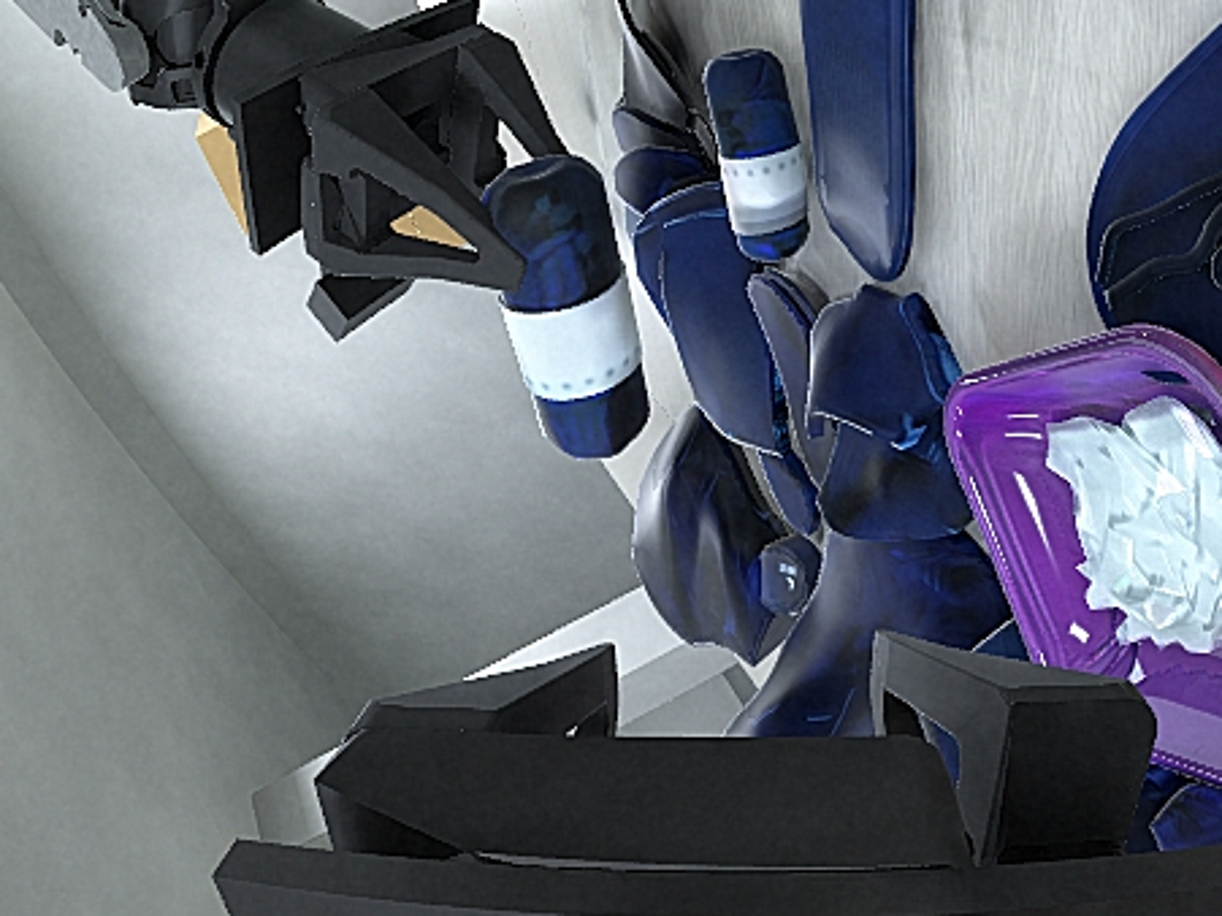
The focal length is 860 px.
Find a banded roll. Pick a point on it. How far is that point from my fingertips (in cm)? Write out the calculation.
Where the fingertips would meet: pixel (744, 666), depth ≈ 17.4 cm
Banded roll: pixel (578, 399), depth ≈ 26.9 cm
Ahead = object depth − fingertip depth = 26.9 − 17.4 = 9.5 cm
Right of the fingertips ≈ -5.2 cm
Down from the fingertips ≈ -7.5 cm
Straight-line distance = √(ahead² + right² + down²) = √(9.5² + (-5.2)² + (-7.5)²) = 13.2 cm
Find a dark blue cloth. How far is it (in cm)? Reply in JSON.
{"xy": [876, 391], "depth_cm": 43.0}
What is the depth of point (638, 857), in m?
0.08
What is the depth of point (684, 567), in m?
0.99
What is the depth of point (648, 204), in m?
0.58
